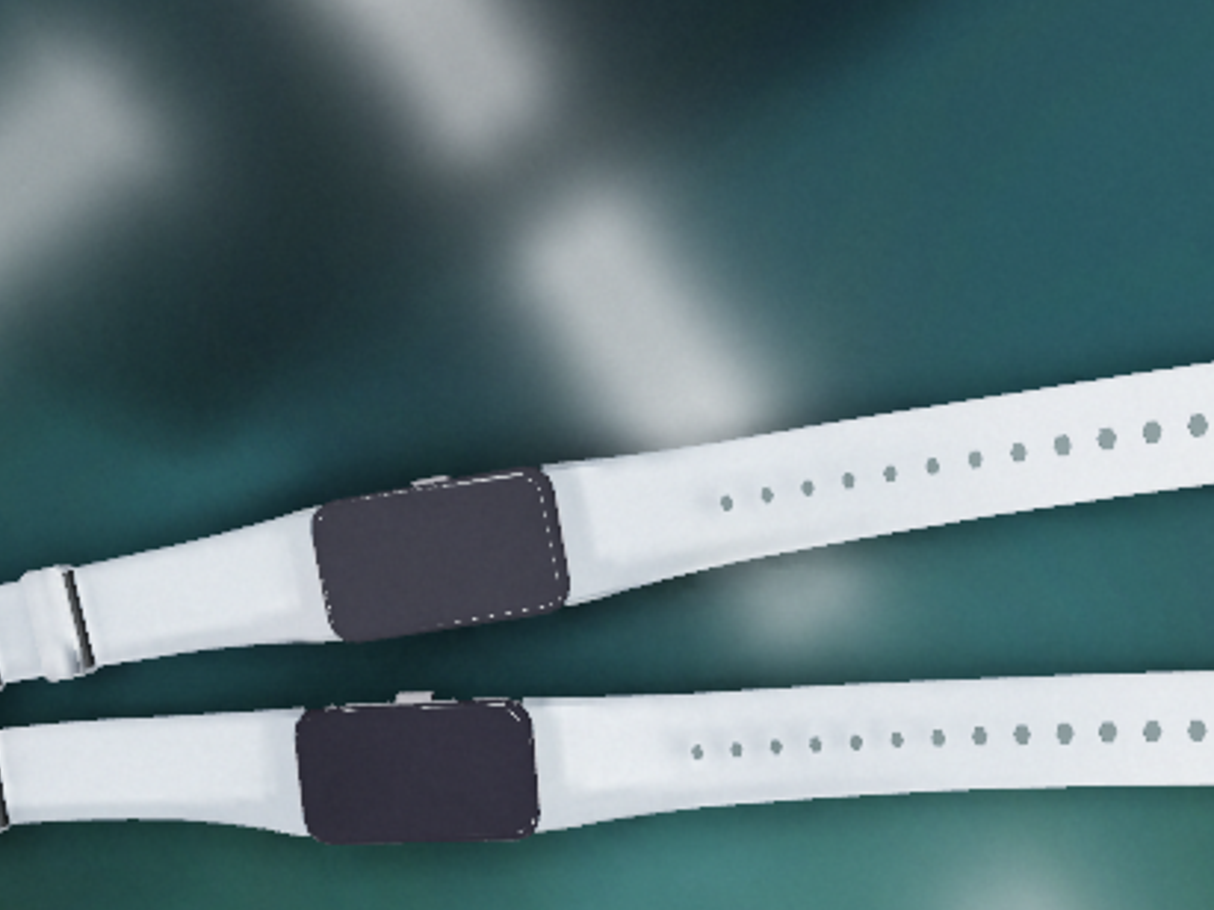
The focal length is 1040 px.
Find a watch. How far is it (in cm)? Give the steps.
Position in the image: (849, 465)
Edge pixels: (659, 452), (678, 575)
Size in the image = √((678 − 659)² + (575 − 452)²) = 124 px
True size ≈ 2.0 cm
Distance = focal length × true size ÷ size in the image = 1040 × 2.0 ÷ 124 = 16.8 cm
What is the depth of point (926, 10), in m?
0.157
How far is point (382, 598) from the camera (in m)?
0.172
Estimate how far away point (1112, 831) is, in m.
0.167
